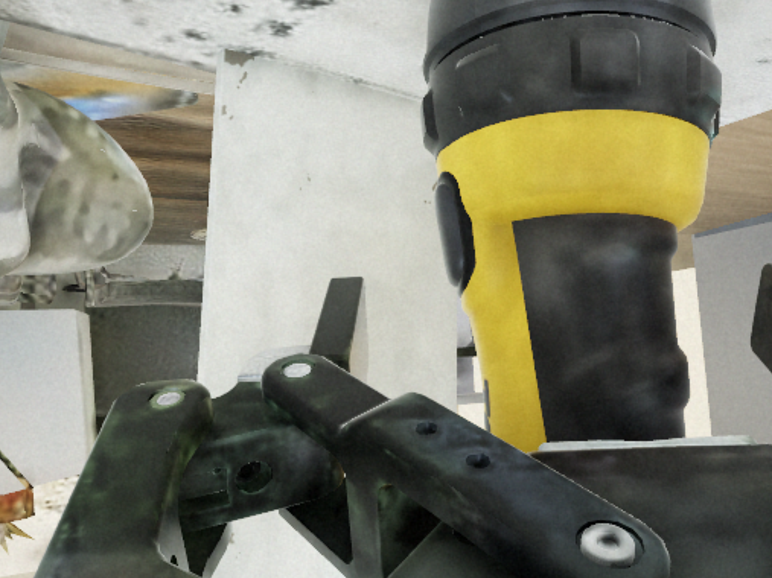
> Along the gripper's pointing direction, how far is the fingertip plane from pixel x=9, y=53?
Approx. 231 mm.
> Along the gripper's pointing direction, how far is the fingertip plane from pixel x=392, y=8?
Approx. 41 mm.
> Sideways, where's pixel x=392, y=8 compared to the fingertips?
Left: 37 mm.
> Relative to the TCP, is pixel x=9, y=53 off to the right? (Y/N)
N.
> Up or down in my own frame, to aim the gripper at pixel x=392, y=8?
Up.
